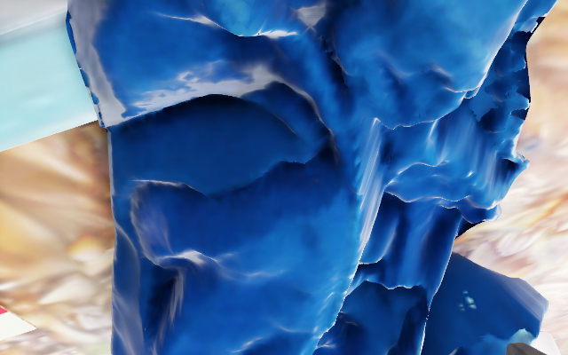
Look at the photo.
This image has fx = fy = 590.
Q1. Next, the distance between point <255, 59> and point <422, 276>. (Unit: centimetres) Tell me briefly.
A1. A string stretched from point <255, 59> to point <422, 276> would measure 8.3 cm.

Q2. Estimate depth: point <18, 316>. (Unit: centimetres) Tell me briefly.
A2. The camera is separated from point <18, 316> by 19.4 cm.

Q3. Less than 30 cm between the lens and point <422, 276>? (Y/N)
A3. Y.

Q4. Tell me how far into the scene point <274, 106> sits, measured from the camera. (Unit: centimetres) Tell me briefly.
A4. From the viewpoint of this photo, point <274, 106> is 12.1 cm away.

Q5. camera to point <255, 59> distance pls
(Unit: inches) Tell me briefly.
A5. The distance from the camera to point <255, 59> is 4.5 in.

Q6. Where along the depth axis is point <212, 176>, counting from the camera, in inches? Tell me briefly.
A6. In this image, the depth of point <212, 176> is roughly 4.9 in.

